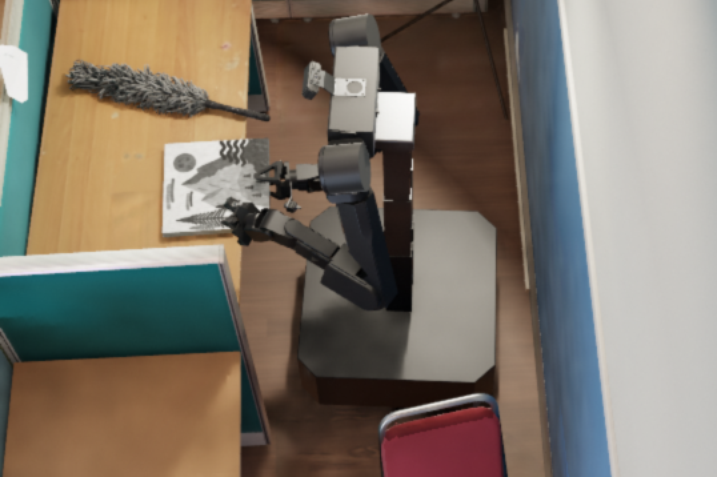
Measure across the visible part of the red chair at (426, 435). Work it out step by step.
True span ≈ 32.7 cm
Edge pixels: (378, 435), (502, 435)
Span in pixels = 502 − 378 = 124 px
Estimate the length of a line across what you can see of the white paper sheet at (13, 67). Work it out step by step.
True span ≈ 14.1 cm
Edge pixels: (13, 46), (13, 98)
Span in pixels = 98 − 46 = 52 px
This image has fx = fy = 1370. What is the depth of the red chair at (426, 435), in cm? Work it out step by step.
Depth = focal length × true span / span in pixels = 1370 × 32.7 / 124 = 361.3 cm
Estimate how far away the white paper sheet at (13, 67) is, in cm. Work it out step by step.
Depth = focal length × true span / span in pixels = 1370 × 14.1 / 52 = 371.5 cm
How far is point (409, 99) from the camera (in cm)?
354.7
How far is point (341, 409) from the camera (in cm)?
436.2
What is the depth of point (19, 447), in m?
3.509
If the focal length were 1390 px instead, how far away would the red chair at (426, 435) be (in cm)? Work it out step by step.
Depth = focal length × true span / span in pixels = 1390 × 32.7 / 124 = 366.6 cm
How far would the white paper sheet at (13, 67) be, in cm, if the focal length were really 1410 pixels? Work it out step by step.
Depth = focal length × true span / span in pixels = 1410 × 14.1 / 52 = 382.3 cm
